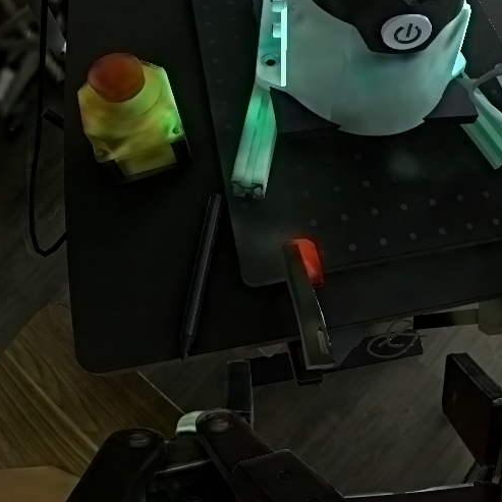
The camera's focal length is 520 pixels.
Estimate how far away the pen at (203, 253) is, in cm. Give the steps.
Actual span ≈ 13.8 cm
Edges: (182, 361), (216, 193)
Span in pixels = sqrt((216 - 182)^2 + (361 - 193)^2) = 171 px
Distance = focal length * actual span / span in pixels = 520 * 13.8 / 171 = 42.0 cm
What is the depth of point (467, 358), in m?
0.15
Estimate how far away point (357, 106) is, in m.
0.37
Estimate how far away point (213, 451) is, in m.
0.11
